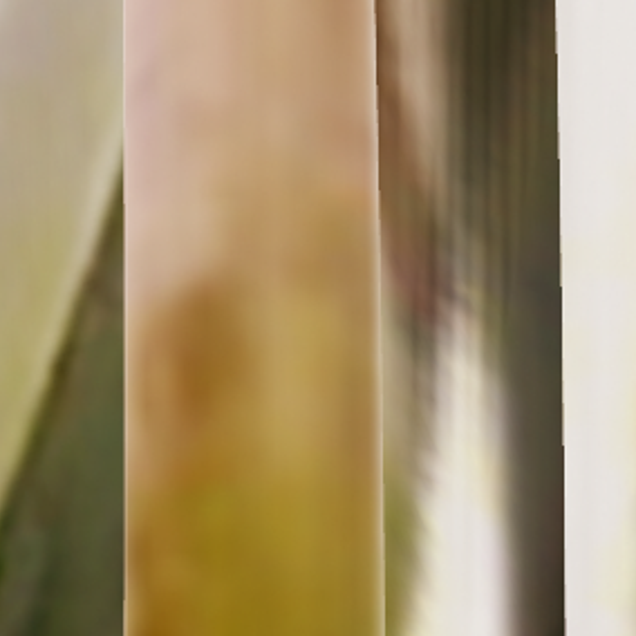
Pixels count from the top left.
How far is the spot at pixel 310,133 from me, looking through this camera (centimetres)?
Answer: 10.7 cm
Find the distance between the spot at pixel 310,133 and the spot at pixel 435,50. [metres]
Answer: 0.081 m
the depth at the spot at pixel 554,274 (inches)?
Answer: 6.4 in
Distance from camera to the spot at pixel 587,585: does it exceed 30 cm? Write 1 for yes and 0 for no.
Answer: 0
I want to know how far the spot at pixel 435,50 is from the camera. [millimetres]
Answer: 184 mm
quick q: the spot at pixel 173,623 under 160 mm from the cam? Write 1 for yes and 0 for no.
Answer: 1
